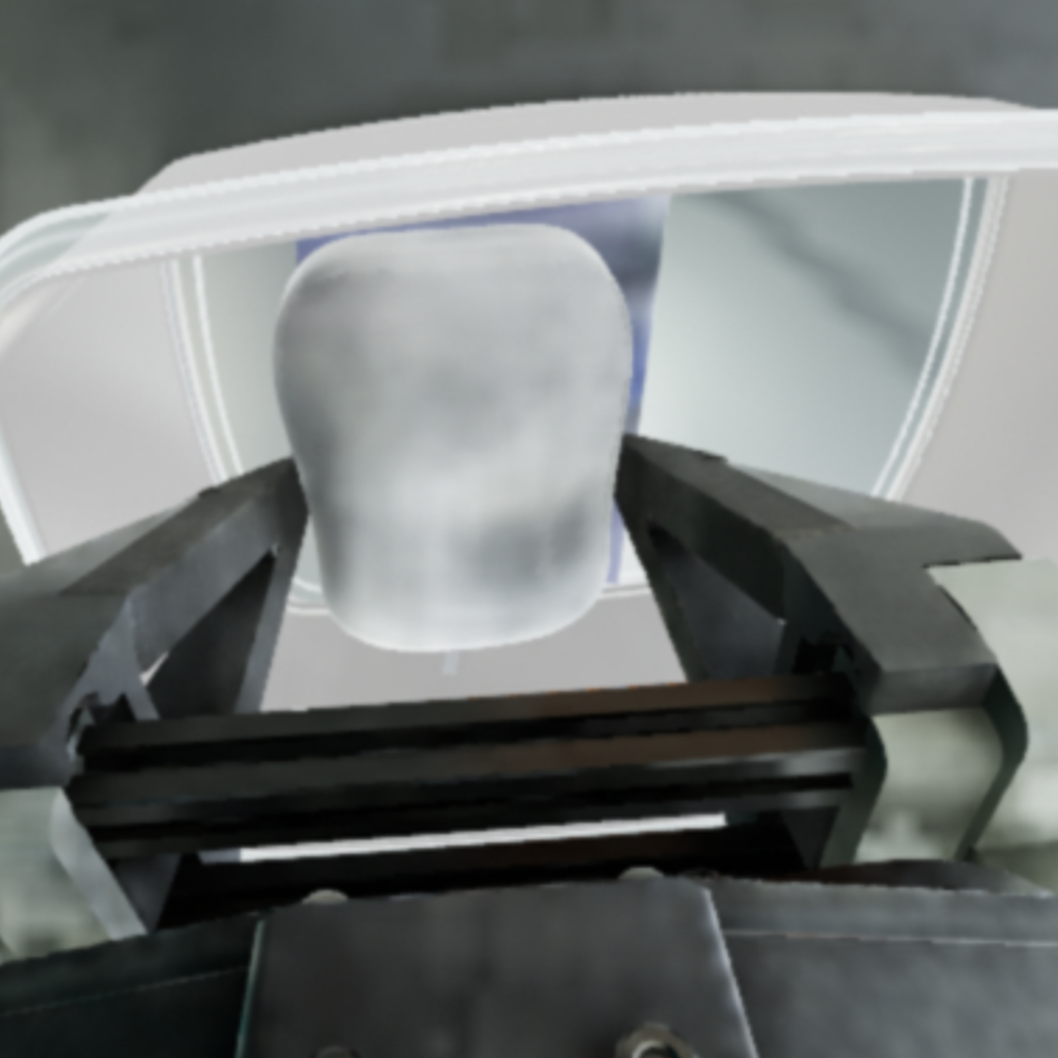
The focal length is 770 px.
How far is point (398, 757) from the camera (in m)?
0.077
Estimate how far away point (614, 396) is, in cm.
12.8
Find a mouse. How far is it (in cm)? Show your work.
Position in the image: (424, 535)
Endpoints: (291, 449), (623, 427)
Span in pixels = √((623 - 291)² + (449 - 427)²) = 333 px
True span ≈ 5.7 cm
Depth = focal length × true span / span in pixels = 770 × 5.7 / 333 = 13.2 cm
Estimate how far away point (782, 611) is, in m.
0.090
